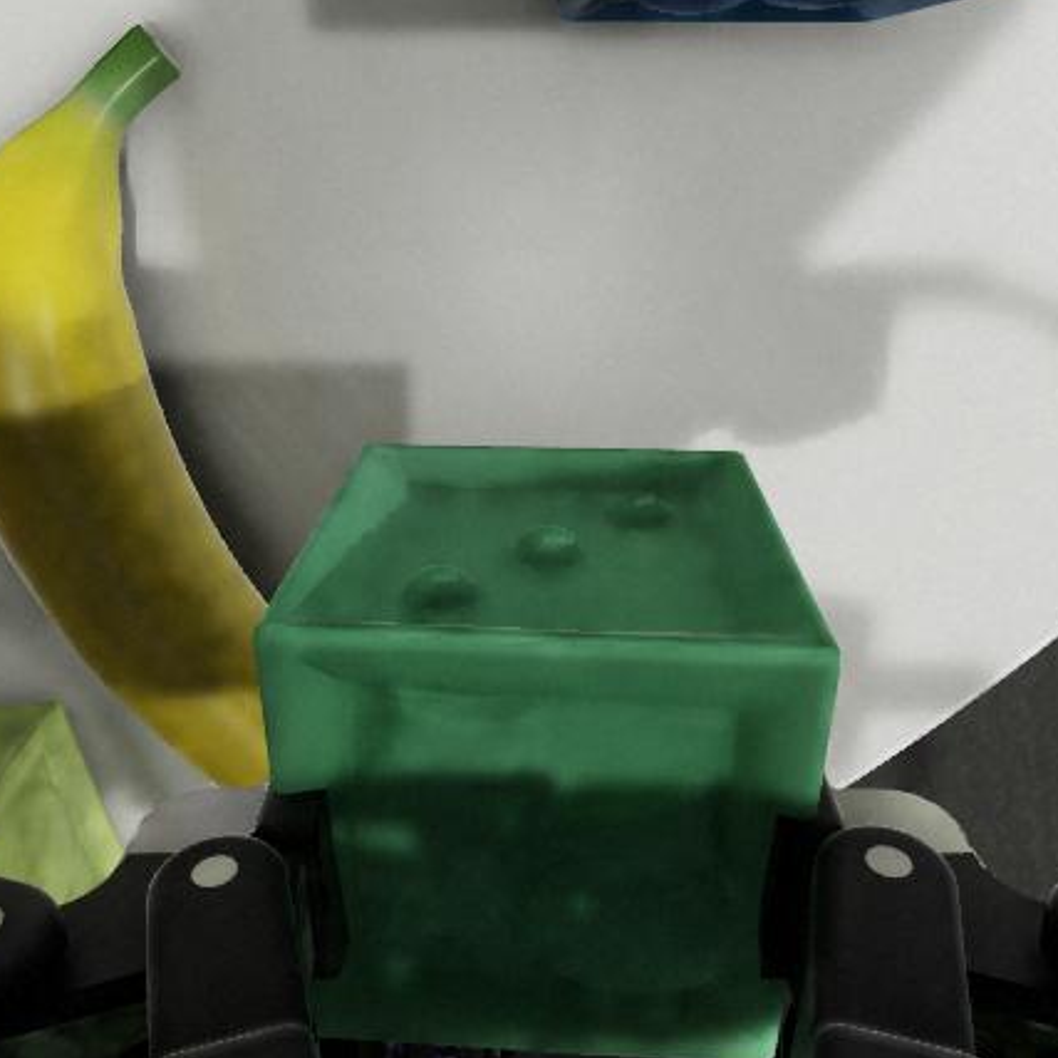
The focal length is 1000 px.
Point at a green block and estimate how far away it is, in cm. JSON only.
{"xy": [454, 640], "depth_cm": 9.1}
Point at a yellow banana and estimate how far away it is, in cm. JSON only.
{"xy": [95, 444], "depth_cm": 17.7}
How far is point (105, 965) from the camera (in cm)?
8.5
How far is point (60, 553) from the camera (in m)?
0.181
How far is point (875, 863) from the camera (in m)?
0.087
